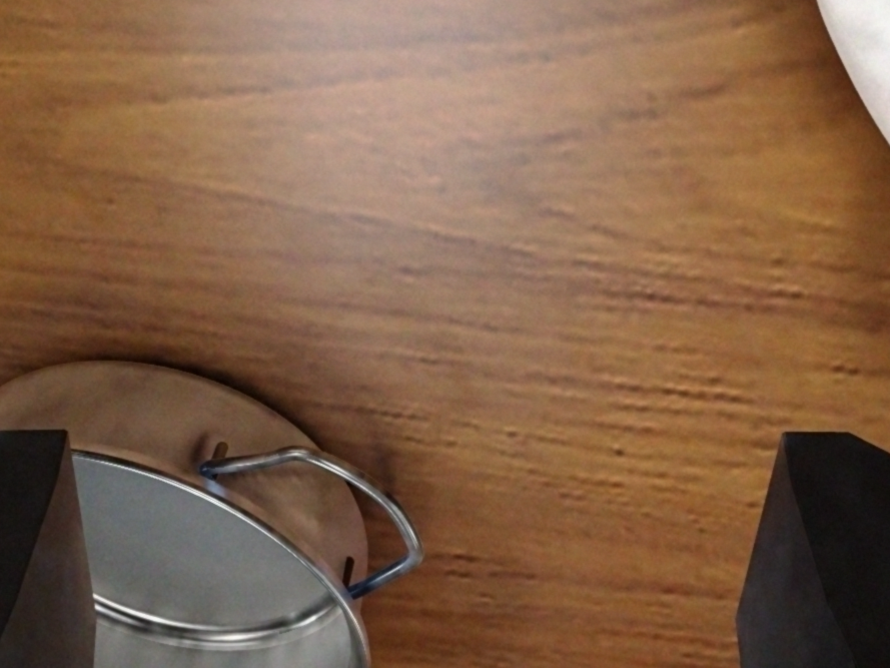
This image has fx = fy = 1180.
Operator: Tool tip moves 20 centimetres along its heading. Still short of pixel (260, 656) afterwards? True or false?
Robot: false
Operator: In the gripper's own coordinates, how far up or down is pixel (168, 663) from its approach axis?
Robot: down: 15.4 centimetres
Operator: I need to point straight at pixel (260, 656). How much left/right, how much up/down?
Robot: left: 3.4 centimetres, then down: 15.0 centimetres
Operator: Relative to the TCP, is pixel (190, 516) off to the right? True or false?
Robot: false
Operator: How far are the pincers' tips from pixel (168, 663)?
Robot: 19.9 centimetres
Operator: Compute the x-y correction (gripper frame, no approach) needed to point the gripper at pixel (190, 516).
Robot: left: 4.7 centimetres, then down: 11.1 centimetres
